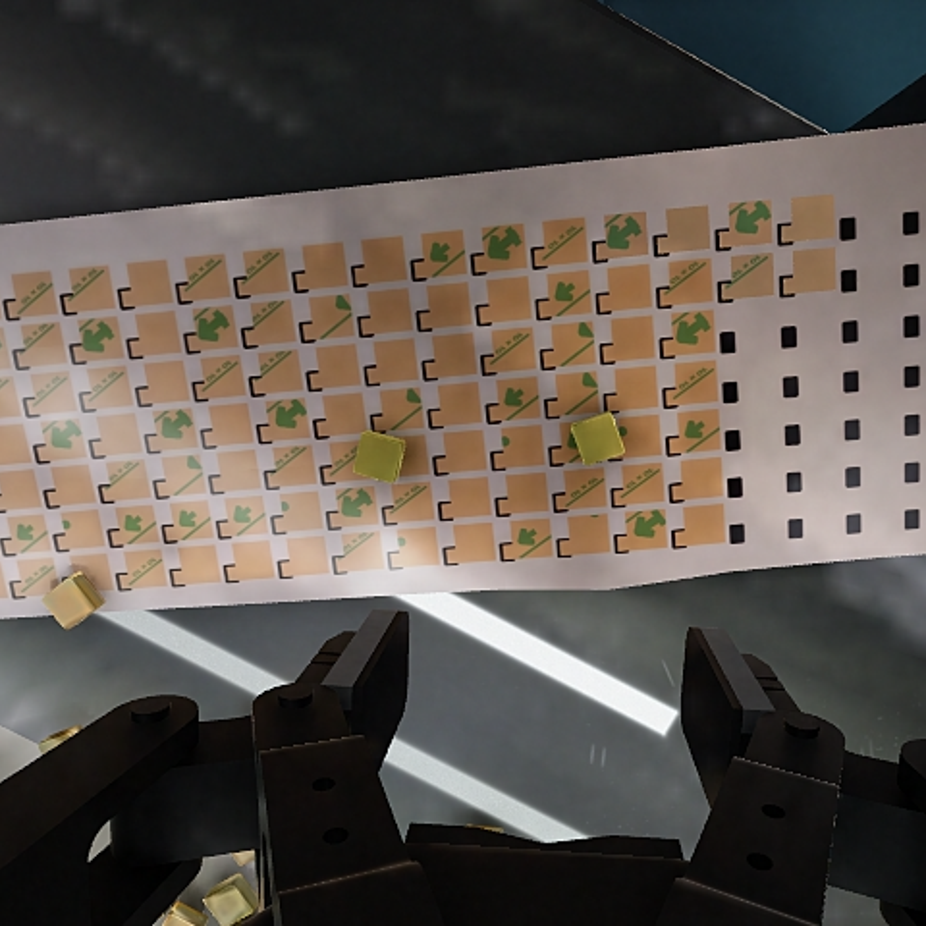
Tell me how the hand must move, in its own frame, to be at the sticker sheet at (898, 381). 3.3 inches to the right, then 2.2 inches up, then 1.7 inches forward
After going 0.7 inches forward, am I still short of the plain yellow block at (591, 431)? yes
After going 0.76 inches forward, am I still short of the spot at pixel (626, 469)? yes
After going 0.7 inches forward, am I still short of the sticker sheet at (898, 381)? yes
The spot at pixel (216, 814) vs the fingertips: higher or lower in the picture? lower
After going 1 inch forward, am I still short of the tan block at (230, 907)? yes
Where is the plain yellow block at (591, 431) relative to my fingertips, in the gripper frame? 0.4 inches to the right, then 1.7 inches up, then 1.5 inches forward
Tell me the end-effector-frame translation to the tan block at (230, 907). 3.5 inches to the left, then 3.6 inches down, then 1.6 inches forward
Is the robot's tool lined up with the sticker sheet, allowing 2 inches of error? no
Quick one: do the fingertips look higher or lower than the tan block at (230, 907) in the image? higher
